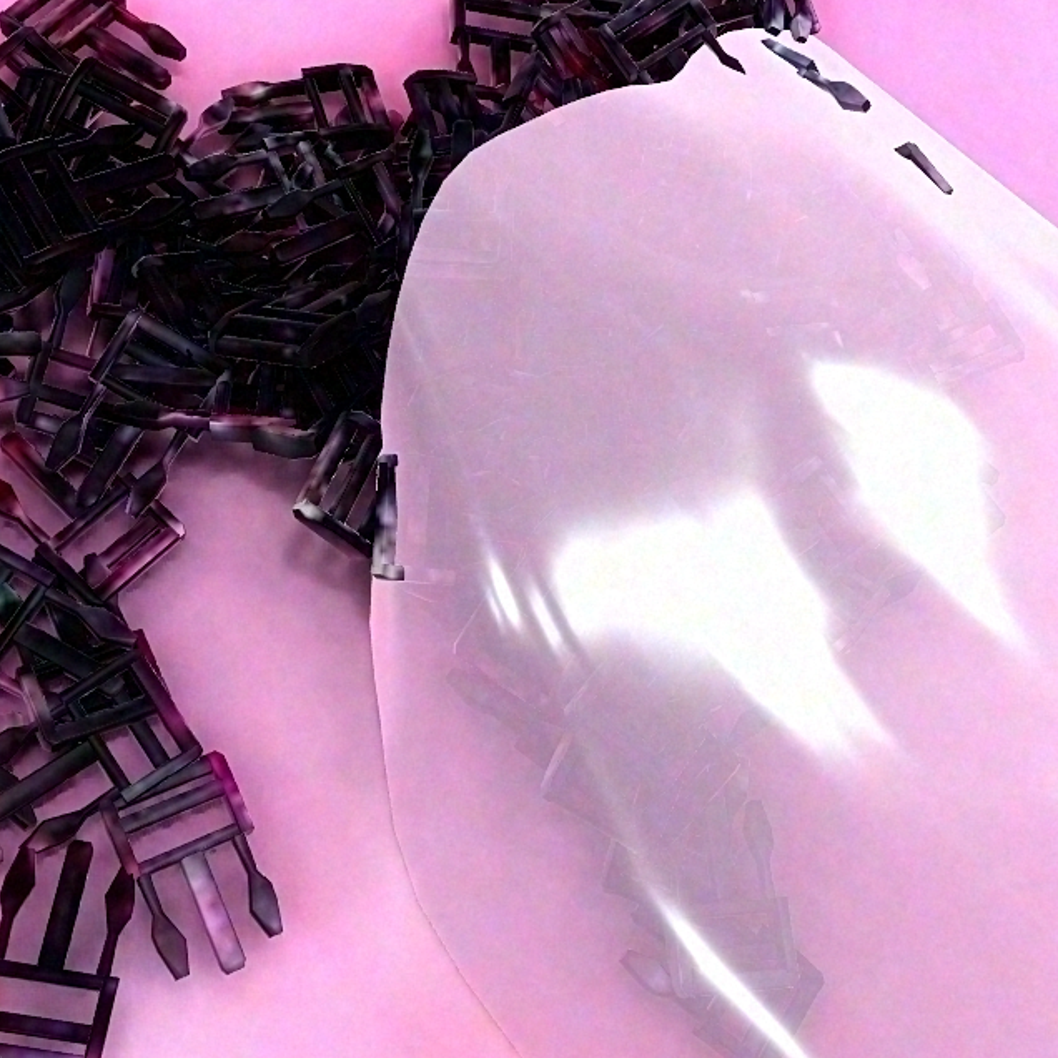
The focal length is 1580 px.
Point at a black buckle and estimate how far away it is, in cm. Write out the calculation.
Position in the image: (346, 494)
Endpoints: (331, 544), (342, 412)
Size in pixels = sqrt((342 - 331)**2 + (544 - 412)**2) = 132 px
Real size ~ 2.4 cm
Depth = focal length * real size / size in pixels = 1580 * 2.4 / 132 = 28.7 cm
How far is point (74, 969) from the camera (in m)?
0.260
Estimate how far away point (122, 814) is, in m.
0.273
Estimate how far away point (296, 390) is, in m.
0.291
